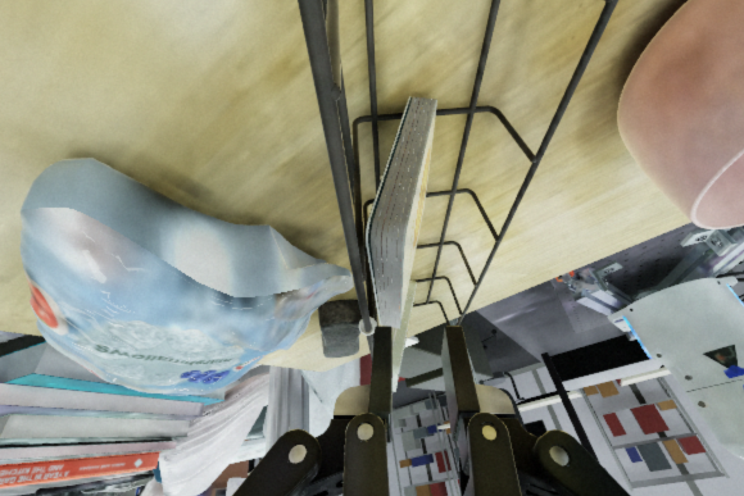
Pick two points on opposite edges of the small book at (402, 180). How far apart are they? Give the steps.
Real span ≈ 11.2 cm
Opposite edges: (377, 309), (419, 97)
Apparent span = √((419 − 377)² + (309 − 97)²) = 216 px
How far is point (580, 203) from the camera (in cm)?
28.2
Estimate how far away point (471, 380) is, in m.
0.104
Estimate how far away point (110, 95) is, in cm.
14.1
